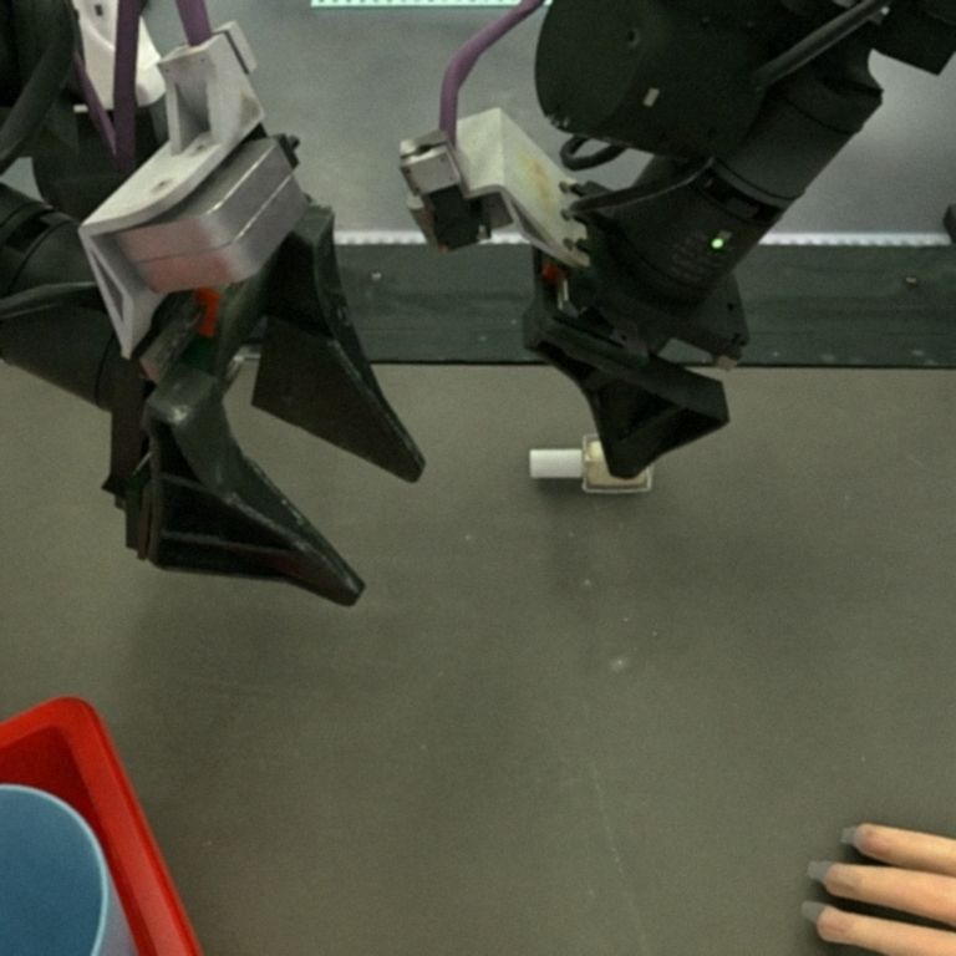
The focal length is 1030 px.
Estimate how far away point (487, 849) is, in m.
0.446
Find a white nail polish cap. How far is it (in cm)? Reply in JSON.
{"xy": [562, 459], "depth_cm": 56.1}
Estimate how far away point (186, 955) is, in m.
0.341
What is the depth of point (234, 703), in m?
0.494
